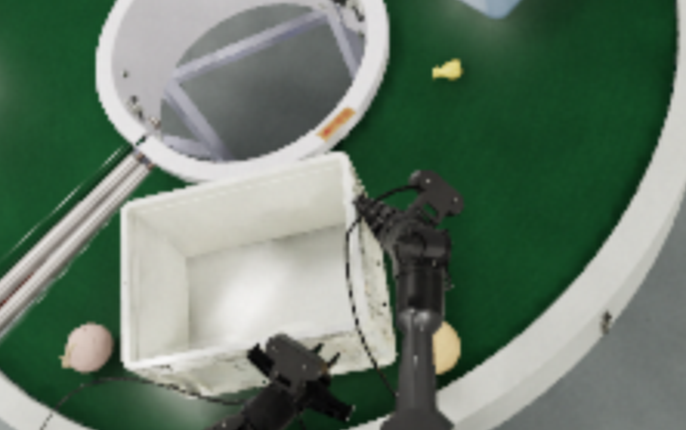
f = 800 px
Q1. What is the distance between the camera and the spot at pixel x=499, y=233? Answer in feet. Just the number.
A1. 4.7

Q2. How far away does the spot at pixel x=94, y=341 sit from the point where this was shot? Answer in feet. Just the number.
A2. 4.7

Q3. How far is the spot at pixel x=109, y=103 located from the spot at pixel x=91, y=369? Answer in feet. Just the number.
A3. 1.9

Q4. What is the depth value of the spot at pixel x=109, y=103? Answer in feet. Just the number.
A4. 5.6

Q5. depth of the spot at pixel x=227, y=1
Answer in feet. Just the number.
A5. 6.6

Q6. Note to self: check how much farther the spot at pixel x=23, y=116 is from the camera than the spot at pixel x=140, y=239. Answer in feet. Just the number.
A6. 1.5

